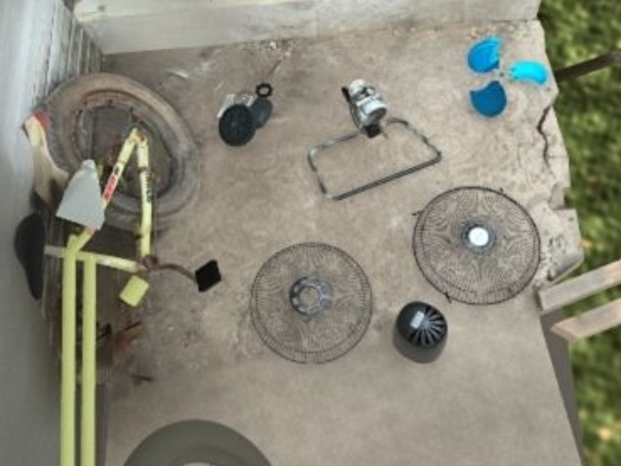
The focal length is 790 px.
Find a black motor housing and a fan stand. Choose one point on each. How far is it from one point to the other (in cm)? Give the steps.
Black motor housing: pixel (419, 320), depth ≈ 179.5 cm
Fan stand: pixel (376, 110), depth ≈ 191.6 cm
Gap in the image plane ≈ 48.9 cm
Depth gap = 191.6 - 179.5 = 12.1 cm
Straight-line distance = sqrt(gap in the image plane^2 + depth gap^2) = sqrt(48.9^2 + 12.1^2) = 50.4 cm
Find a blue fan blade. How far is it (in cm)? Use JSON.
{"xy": [483, 98], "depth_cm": 215.9}
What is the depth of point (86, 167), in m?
1.774
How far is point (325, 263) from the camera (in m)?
1.979
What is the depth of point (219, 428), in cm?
175.2
